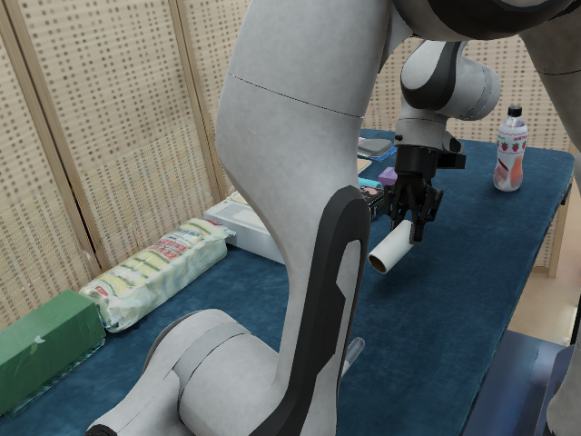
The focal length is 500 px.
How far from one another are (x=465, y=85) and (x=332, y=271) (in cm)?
53.3

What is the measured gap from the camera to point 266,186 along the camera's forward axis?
1.149ft

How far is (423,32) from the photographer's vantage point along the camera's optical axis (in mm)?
364

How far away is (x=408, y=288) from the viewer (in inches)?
37.64

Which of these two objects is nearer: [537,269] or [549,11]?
[549,11]

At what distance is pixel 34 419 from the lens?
0.79 metres

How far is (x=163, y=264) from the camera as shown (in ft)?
3.27

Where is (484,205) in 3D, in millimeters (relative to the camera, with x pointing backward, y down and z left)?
(-1196, -30, -469)

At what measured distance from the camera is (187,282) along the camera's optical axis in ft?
3.41

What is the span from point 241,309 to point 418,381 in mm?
362

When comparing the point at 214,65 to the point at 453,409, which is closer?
the point at 453,409

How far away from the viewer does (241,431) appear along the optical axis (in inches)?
14.91

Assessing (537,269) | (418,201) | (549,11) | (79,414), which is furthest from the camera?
(537,269)

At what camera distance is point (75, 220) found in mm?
1363

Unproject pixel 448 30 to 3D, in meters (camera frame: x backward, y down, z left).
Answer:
(-0.334, -0.126, -0.106)

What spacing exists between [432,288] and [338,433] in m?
0.36

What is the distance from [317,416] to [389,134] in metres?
1.41
